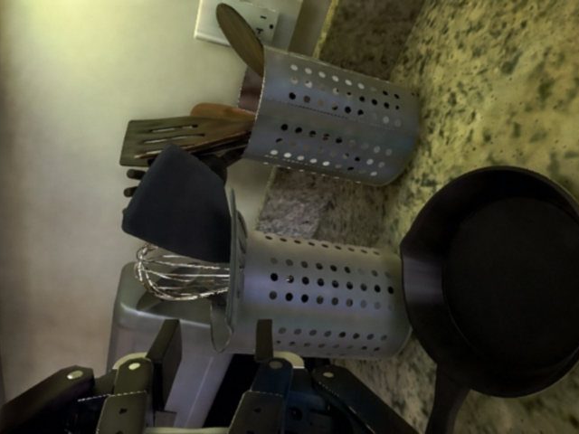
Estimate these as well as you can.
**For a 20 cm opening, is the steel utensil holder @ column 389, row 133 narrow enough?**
Yes.

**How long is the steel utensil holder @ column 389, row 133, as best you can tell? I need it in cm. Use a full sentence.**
In the real world, the longest dimension of the steel utensil holder @ column 389, row 133 is about 21.4 cm.

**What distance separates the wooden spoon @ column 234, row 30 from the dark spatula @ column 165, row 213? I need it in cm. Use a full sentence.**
A straight line from the wooden spoon @ column 234, row 30 to the dark spatula @ column 165, row 213 would be 21.9 cm long.

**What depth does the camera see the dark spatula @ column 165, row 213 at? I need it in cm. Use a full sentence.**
The depth of the dark spatula @ column 165, row 213 is 29.5 cm.

